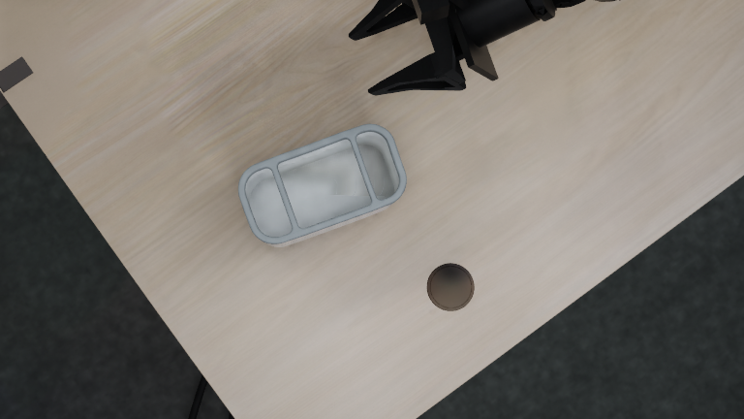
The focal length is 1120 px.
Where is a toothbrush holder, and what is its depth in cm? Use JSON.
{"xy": [297, 184], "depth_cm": 112.5}
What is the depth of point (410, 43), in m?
1.154
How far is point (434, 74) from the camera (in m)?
0.900
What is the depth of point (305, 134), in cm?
113.9
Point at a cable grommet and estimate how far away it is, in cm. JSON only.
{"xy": [450, 277], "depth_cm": 113.3}
